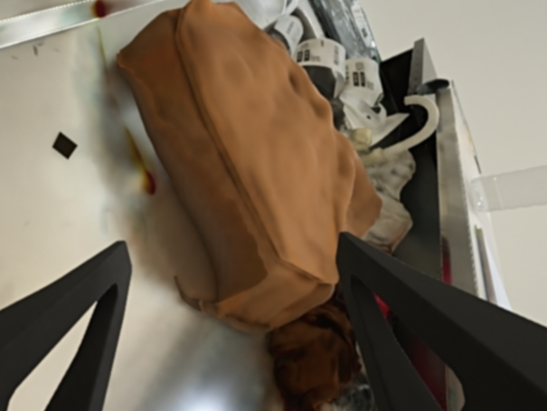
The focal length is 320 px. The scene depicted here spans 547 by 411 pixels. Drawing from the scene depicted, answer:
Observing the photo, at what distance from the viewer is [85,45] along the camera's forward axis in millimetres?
282

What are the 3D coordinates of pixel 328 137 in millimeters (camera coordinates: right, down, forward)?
(65, -87, 404)

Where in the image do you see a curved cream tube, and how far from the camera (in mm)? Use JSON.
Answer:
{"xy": [395, 149], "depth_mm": 686}

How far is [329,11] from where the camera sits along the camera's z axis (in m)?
0.887

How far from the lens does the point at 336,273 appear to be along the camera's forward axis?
1.104 feet

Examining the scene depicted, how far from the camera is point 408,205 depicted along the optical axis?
98.7 cm

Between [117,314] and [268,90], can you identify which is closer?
[117,314]

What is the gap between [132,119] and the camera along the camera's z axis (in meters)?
0.316

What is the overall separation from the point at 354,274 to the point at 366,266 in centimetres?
1.3

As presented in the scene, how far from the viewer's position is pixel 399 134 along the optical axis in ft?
4.422

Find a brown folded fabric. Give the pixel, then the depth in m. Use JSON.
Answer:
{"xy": [259, 129], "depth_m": 0.308}

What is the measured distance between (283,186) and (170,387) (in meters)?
0.217

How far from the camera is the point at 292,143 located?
0.337 m

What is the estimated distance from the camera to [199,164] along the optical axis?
286 millimetres

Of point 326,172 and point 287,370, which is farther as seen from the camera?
point 287,370

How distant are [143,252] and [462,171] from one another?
49.5 centimetres

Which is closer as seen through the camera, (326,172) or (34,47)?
(34,47)

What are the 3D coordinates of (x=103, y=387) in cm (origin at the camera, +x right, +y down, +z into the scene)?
(-5.0, 5.2, 9.2)

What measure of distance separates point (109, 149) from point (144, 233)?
88 mm

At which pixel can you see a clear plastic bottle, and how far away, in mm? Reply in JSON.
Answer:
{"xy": [520, 189], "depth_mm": 546}
